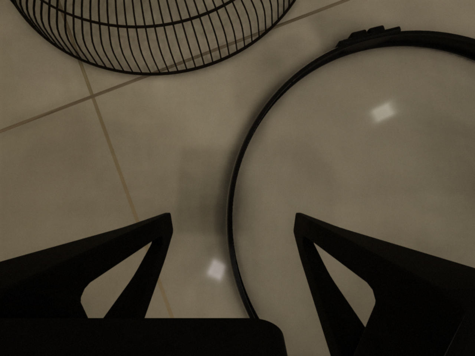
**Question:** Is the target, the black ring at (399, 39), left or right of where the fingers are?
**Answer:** right

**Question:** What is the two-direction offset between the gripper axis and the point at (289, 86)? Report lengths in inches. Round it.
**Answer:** right 2 in; up 3 in

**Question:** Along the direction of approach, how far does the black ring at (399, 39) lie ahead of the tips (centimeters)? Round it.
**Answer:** 11 cm

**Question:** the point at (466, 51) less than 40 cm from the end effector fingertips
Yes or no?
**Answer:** yes

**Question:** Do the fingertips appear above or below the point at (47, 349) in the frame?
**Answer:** above

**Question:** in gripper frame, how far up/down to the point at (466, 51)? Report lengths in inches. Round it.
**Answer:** up 4 in

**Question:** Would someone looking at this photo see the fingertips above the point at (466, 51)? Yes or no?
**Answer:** no

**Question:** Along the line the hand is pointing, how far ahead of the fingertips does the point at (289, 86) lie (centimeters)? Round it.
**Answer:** 9 cm

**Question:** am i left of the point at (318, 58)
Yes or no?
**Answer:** yes

